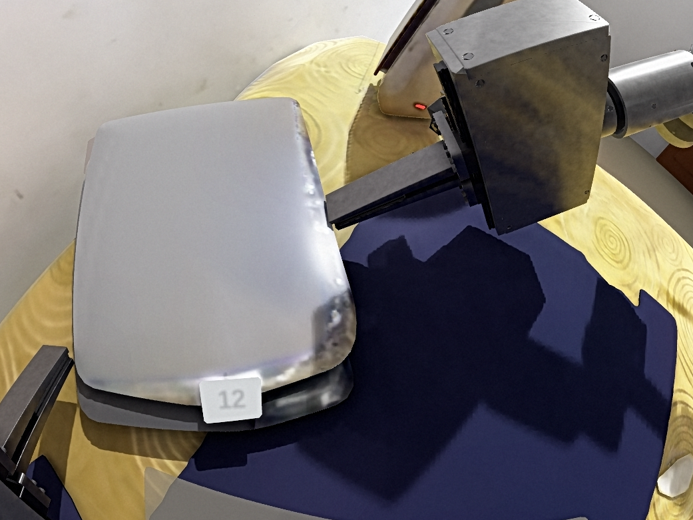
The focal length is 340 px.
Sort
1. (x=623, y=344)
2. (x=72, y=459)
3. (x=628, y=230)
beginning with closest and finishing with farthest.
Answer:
(x=72, y=459)
(x=623, y=344)
(x=628, y=230)

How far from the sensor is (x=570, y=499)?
0.18 metres

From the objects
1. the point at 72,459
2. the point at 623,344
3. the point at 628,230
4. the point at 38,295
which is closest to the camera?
the point at 72,459

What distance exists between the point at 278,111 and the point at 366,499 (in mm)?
307

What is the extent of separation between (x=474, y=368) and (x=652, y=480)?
0.747ft

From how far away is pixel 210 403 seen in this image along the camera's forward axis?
16.6 centimetres

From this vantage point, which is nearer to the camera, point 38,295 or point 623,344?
point 38,295

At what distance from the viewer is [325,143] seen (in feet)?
1.06

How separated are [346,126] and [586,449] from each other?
14.76 inches

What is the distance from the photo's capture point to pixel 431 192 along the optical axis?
21.2 centimetres

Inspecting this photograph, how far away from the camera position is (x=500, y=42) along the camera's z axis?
0.12 m

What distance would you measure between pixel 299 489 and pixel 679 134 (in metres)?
0.40

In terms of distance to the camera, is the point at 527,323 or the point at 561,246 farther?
the point at 561,246

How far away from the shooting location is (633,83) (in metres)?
0.14

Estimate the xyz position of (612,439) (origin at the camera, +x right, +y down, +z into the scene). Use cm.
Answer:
(21.9, 15.4, 19.9)

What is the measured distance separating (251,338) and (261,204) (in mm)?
93

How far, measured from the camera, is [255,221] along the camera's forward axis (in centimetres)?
22.1

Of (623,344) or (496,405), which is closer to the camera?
(496,405)

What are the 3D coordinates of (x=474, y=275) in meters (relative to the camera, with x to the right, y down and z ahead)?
(0.102, 0.013, 0.262)

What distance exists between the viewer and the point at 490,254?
10.79 inches

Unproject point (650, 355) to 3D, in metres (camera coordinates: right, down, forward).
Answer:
(0.301, 0.100, 0.239)

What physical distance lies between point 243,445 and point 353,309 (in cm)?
11.1

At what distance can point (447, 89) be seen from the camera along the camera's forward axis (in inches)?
5.51
